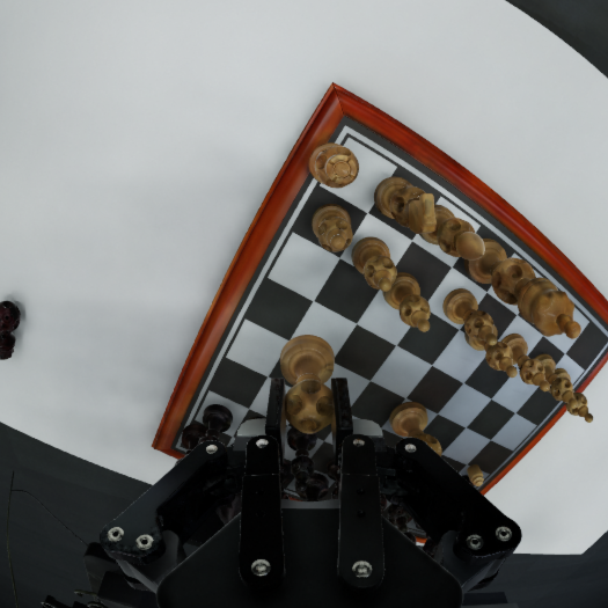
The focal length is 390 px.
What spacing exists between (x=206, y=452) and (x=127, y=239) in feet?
0.745

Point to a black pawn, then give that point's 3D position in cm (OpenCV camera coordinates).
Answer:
(217, 423), at (-7.6, 10.3, 31.8)

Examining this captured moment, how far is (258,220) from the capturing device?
0.901ft

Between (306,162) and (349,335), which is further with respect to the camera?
(349,335)

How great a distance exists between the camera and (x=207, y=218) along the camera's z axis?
289 millimetres

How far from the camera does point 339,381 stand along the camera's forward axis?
6.82 inches

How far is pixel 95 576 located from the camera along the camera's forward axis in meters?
0.416

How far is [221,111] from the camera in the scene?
10.20 inches

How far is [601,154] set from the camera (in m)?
0.255

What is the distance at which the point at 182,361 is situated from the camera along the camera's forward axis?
33.7cm

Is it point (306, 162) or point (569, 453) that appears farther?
point (569, 453)

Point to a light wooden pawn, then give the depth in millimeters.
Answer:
(363, 256), 269 millimeters

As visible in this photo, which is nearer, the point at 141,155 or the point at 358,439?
the point at 358,439

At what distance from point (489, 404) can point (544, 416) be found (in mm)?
78

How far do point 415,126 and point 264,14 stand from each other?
0.141 m

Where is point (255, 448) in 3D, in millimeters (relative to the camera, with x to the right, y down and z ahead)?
(-18, 53, 134)

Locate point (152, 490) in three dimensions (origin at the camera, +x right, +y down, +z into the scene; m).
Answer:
(-0.051, 0.060, 0.110)

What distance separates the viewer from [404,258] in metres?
0.280

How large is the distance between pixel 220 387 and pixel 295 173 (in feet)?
0.617
